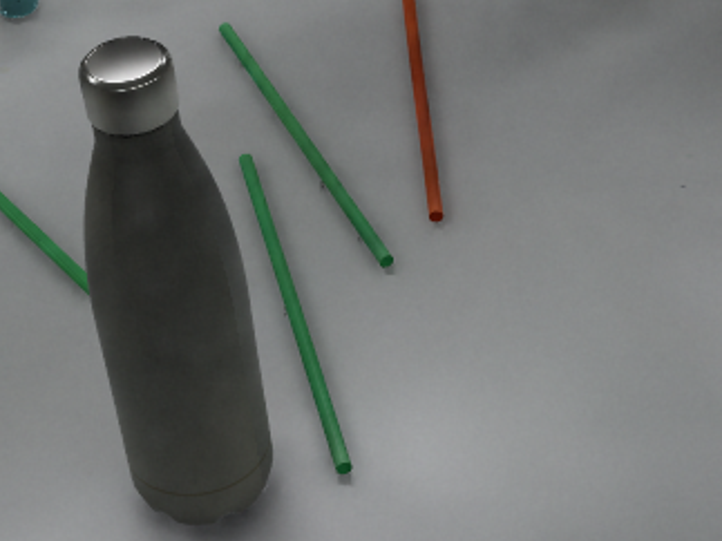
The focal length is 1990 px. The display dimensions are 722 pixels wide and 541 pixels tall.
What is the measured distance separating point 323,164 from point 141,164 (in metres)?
0.33

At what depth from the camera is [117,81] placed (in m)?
0.79

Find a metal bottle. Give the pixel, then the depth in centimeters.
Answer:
(155, 327), 84.9 centimeters

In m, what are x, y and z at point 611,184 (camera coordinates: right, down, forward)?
(0.139, -0.048, 1.108)

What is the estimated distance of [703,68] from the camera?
1181 mm

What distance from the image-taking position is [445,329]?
103.2 centimetres

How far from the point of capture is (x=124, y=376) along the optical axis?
0.88 meters

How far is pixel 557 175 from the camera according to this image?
3.666 ft

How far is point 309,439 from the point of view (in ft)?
3.22

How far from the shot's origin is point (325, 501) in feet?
3.12

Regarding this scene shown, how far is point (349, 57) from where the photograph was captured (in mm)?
1218

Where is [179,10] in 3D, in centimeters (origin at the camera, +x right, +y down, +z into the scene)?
(-11.6, -16.7, 127.2)

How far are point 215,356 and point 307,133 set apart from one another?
1.051ft
